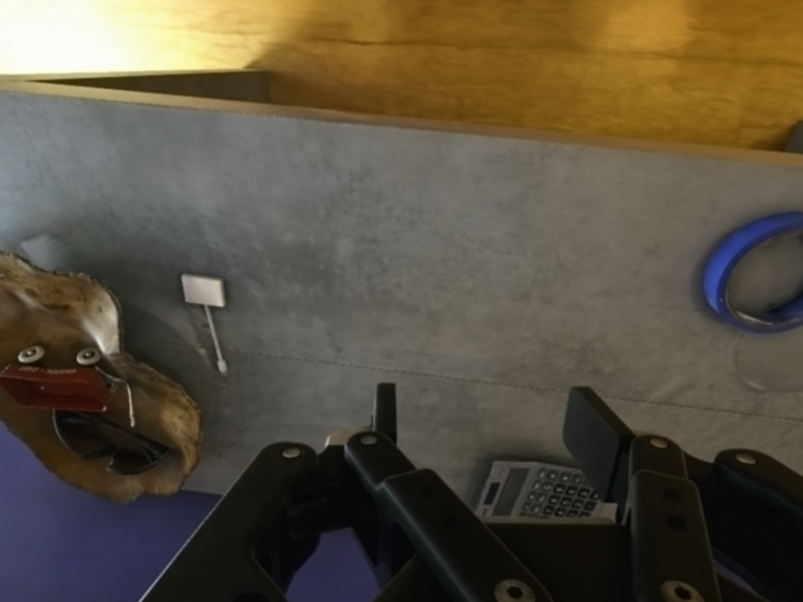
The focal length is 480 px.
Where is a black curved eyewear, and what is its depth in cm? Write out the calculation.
Location: (74, 431)
Edges: (53, 419), (155, 466)
Apparent size = sqrt((155 - 53)**2 + (466 - 419)**2) = 112 px
Real size ~ 12.2 cm
Distance = focal length * real size / apparent size = 480 * 12.2 / 112 = 52.3 cm
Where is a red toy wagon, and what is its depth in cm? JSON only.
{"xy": [51, 388], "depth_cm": 49.8}
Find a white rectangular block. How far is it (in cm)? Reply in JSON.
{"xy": [206, 293], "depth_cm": 45.4}
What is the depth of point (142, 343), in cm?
50.1
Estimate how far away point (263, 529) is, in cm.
9.1
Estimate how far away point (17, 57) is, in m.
1.055
